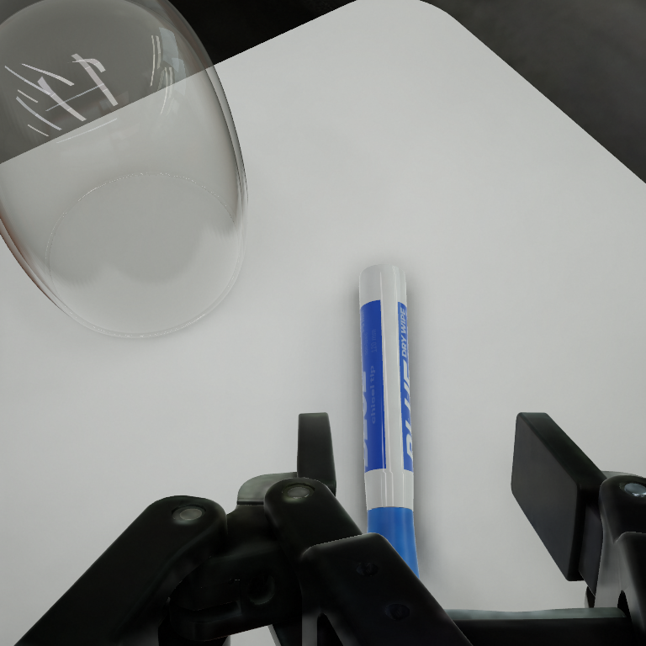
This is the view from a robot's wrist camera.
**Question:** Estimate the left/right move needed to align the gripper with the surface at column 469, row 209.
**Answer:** 4.7 cm to the right

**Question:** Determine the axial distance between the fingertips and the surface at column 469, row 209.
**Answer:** ~14.5 cm

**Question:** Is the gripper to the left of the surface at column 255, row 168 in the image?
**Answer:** No

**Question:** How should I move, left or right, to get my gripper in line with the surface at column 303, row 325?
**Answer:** Left

